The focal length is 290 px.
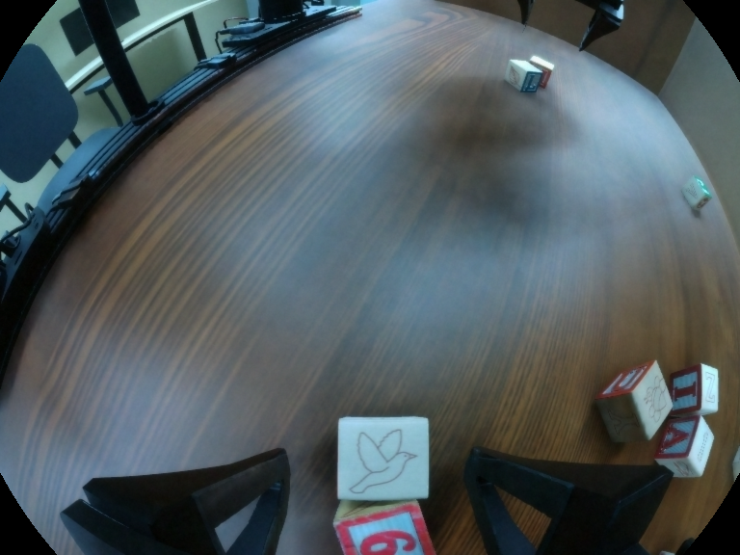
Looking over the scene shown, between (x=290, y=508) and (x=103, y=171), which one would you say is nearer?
(x=290, y=508)

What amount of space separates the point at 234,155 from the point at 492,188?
7.48 inches

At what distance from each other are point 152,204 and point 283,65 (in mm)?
233

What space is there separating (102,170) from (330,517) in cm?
32.0

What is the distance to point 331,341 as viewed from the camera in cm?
13.0

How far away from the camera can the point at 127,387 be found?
11.4cm

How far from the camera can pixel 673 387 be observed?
103 mm

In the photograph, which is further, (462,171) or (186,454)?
(462,171)

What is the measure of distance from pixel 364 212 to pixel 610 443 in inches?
7.73

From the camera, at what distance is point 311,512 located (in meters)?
0.09

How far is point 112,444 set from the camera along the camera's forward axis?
0.10 metres

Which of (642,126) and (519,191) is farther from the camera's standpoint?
(642,126)

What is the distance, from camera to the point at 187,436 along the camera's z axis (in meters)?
0.11

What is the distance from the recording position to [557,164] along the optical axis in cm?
19.0

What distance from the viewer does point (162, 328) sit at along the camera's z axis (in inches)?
5.16

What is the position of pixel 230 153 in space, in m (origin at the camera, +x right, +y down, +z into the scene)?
(-0.109, -0.097, 0.193)

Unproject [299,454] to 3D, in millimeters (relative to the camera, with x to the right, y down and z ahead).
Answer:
(-31, 77, 107)

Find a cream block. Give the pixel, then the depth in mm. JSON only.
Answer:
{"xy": [633, 413], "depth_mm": 84}
